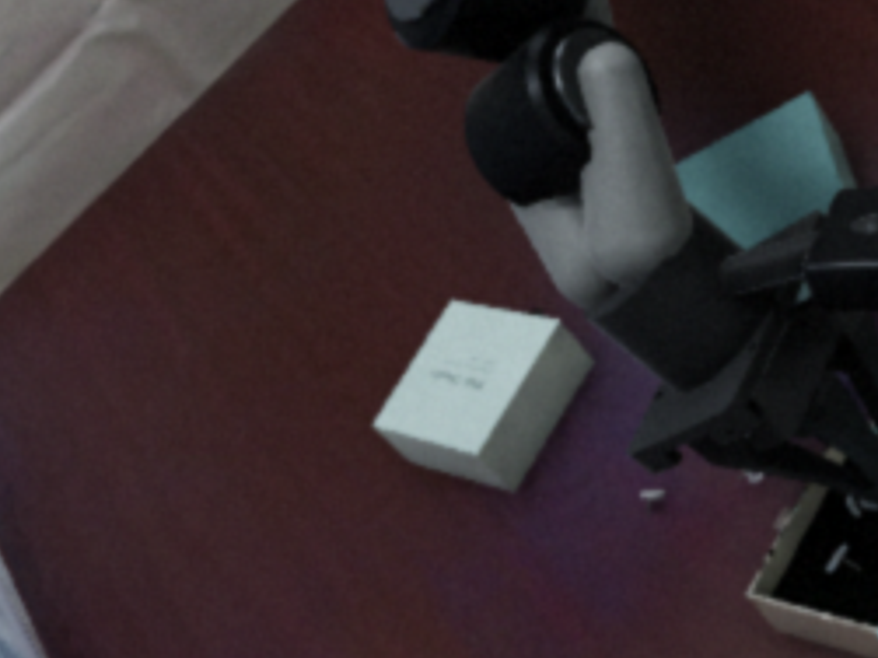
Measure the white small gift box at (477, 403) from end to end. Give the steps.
Actual size ≈ 9.8 cm
Edges: (438, 468), (535, 308)
Size in the image = √((535 - 438)² + (468 - 308)²) = 187 px
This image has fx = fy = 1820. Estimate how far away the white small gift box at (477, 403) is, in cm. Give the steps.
Depth = focal length × actual size / size in the image = 1820 × 9.8 / 187 = 95.4 cm
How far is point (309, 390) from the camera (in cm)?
104.1
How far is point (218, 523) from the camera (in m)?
1.02
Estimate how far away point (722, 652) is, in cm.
77.3
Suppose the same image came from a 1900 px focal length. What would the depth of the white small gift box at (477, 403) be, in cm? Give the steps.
Depth = focal length × actual size / size in the image = 1900 × 9.8 / 187 = 99.6 cm
